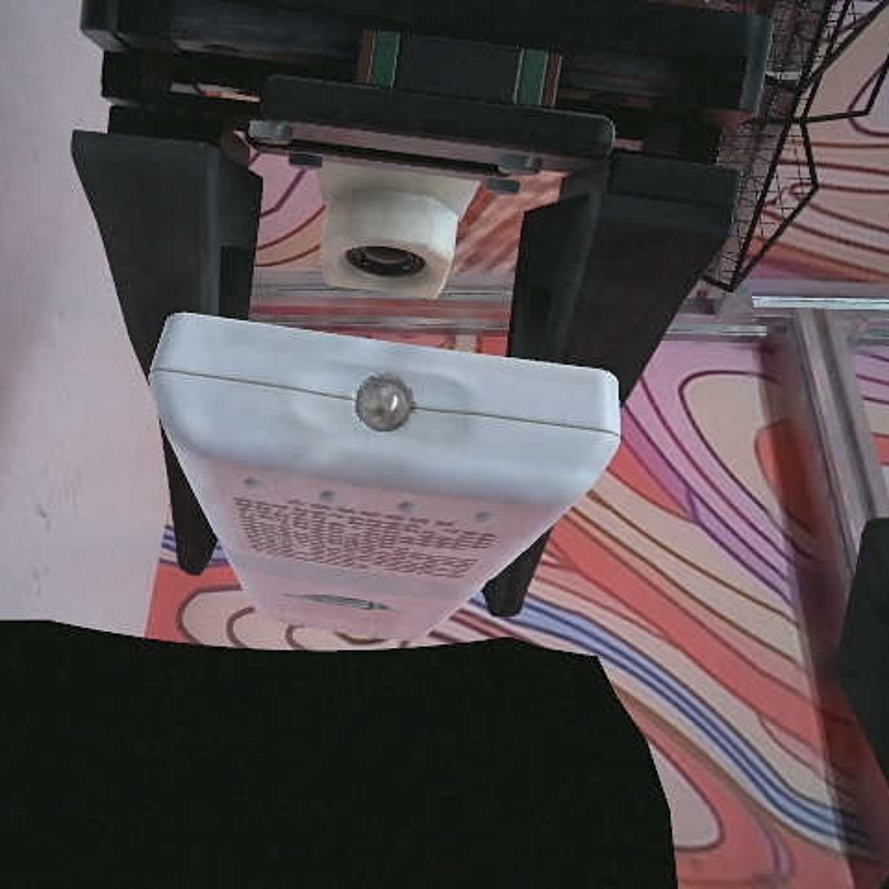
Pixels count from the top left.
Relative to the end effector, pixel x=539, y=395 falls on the right.
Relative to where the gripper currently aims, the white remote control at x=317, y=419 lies 0.003m left and 0.013m up.
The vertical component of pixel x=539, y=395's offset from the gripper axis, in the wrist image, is 0.016m up.
